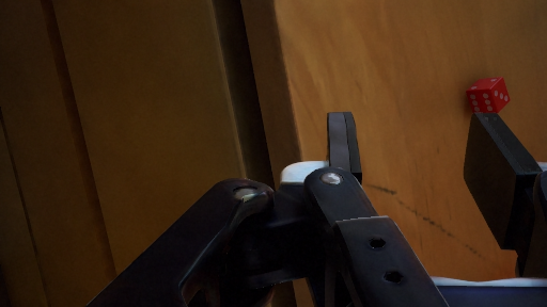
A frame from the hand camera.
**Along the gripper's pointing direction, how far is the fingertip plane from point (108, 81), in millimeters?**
Roughly 195 millimeters.

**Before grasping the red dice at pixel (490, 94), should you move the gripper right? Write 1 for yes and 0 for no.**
1

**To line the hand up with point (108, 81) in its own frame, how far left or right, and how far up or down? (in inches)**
Aligning the claw with point (108, 81) in the gripper's frame takes 6.1 inches left and 2.1 inches down.

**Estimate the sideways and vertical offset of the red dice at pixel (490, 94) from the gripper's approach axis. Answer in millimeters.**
Move the gripper 67 millimeters right and 34 millimeters down.

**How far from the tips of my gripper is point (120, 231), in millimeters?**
approx 299 millimeters

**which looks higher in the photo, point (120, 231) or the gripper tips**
In the photo, the gripper tips appear higher than point (120, 231).

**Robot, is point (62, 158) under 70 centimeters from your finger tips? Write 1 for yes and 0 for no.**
1

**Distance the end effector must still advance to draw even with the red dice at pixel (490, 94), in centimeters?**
Looks like 13.2 centimeters.

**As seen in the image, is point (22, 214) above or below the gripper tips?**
Point (22, 214) appears below the gripper tips in the image.

